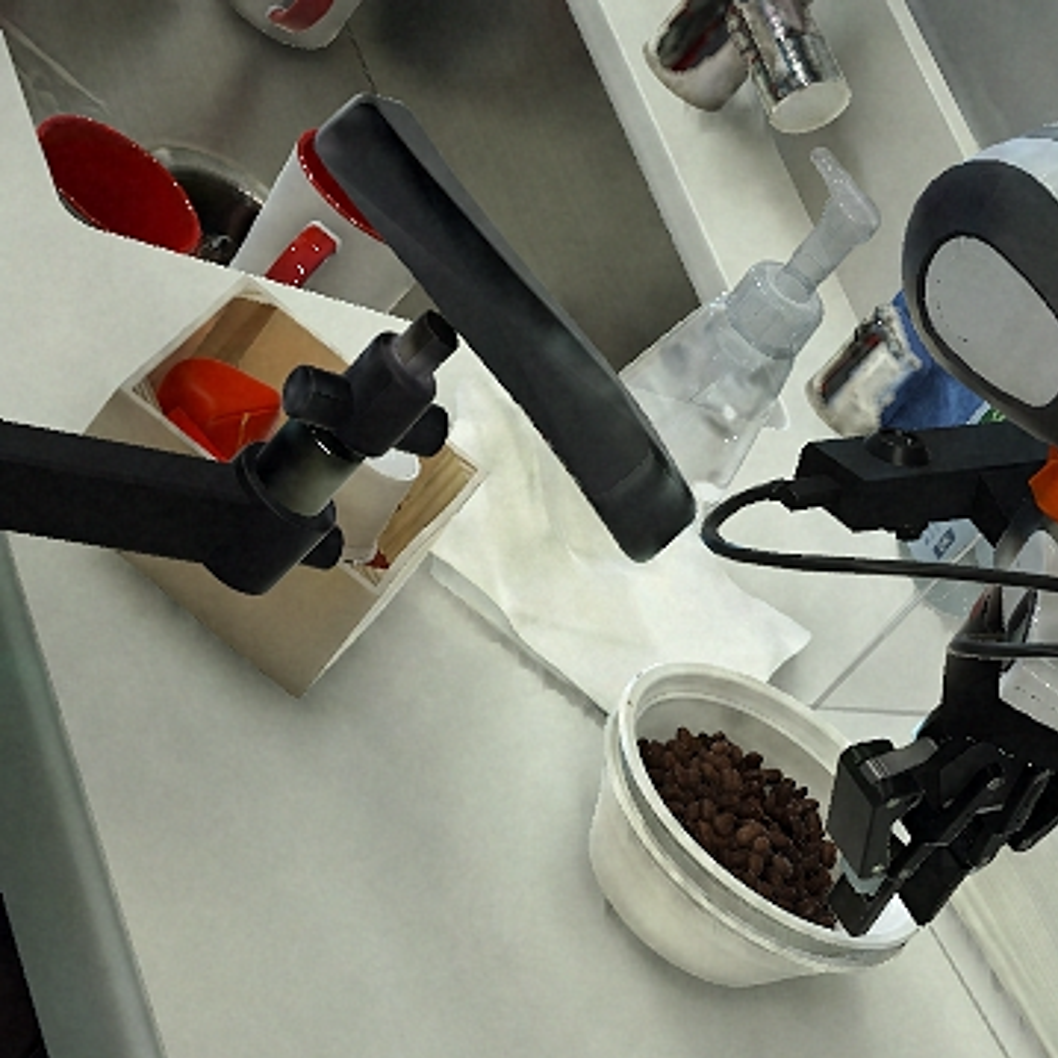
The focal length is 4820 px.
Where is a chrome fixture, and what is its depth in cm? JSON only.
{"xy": [808, 95], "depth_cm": 242.3}
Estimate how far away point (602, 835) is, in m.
1.950
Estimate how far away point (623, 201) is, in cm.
247.1
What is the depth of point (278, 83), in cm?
261.8
